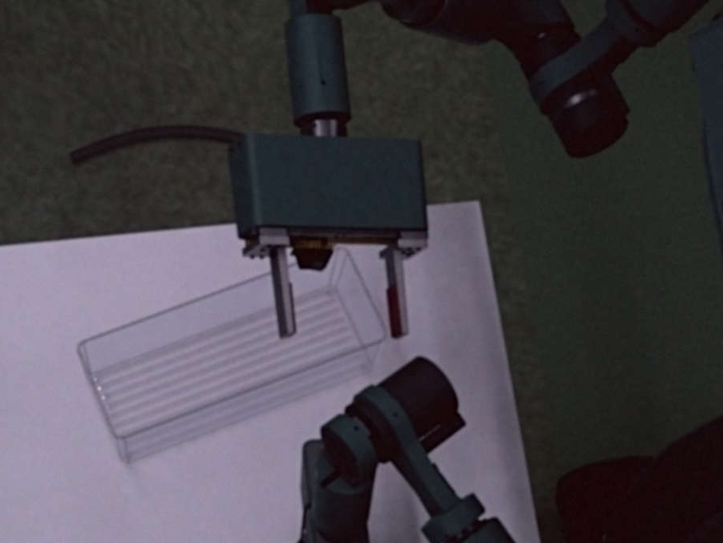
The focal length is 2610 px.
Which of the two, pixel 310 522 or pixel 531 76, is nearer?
pixel 310 522

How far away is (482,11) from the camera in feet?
7.151

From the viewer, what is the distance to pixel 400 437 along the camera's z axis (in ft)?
6.448

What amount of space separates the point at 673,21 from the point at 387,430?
46.5 cm

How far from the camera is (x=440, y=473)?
1.981 m

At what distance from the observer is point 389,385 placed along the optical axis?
6.499 ft

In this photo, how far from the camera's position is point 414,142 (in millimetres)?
2065

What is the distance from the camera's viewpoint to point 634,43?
2.207 m

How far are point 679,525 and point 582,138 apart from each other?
0.648 m

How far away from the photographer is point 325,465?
2006 millimetres

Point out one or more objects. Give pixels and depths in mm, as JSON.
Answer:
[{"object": "clear plastic tray", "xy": [149, 374], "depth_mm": 2316}]

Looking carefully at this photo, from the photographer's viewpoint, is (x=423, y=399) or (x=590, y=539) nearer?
(x=423, y=399)

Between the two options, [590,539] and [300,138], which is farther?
[590,539]

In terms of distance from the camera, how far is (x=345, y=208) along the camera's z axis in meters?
2.024

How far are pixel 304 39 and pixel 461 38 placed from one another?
19.0 cm

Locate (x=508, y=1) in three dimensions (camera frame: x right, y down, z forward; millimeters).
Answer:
(127, -232, 2251)

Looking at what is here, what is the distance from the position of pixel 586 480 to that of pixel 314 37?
1.028 m

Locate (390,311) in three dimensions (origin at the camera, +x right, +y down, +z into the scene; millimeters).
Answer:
(23, 32, 2046)
